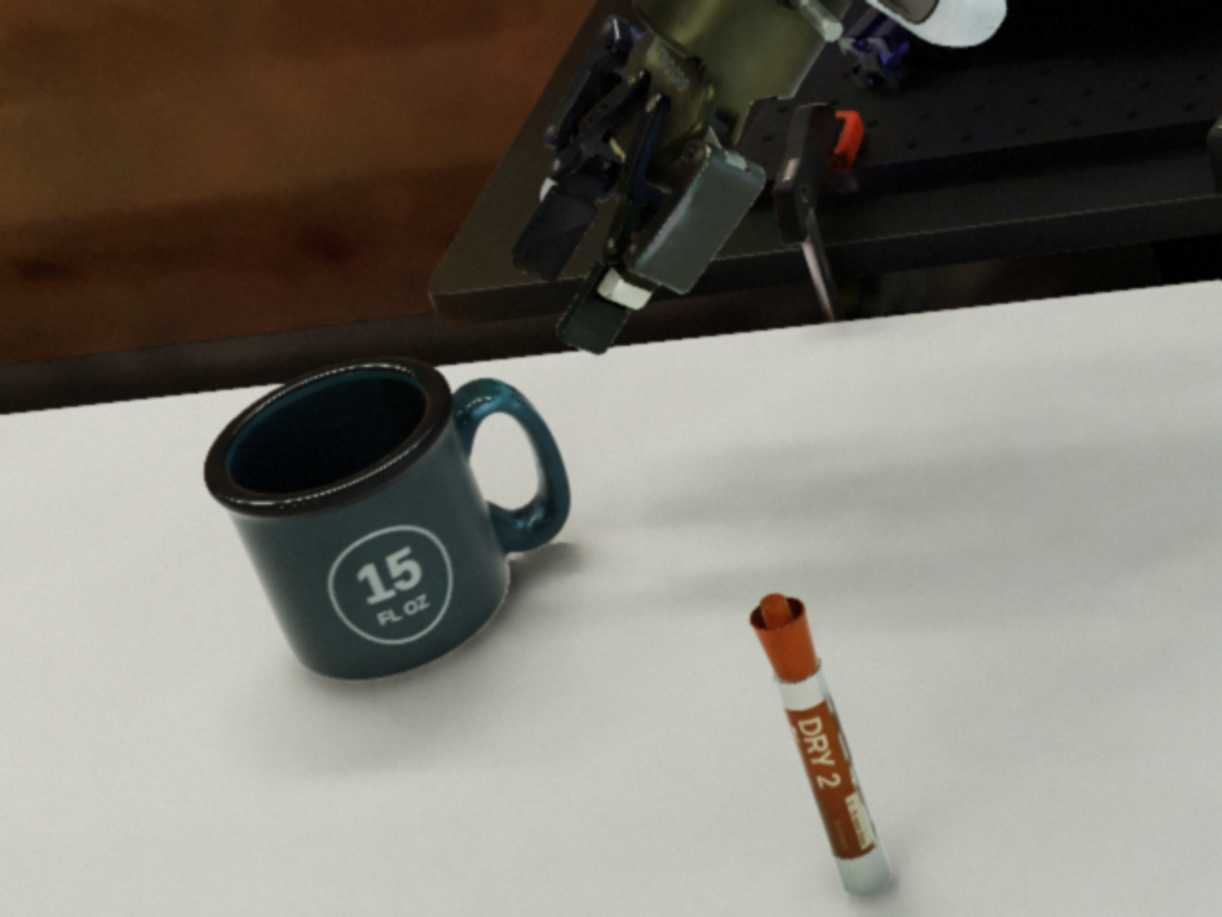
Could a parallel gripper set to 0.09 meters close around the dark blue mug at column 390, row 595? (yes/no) no
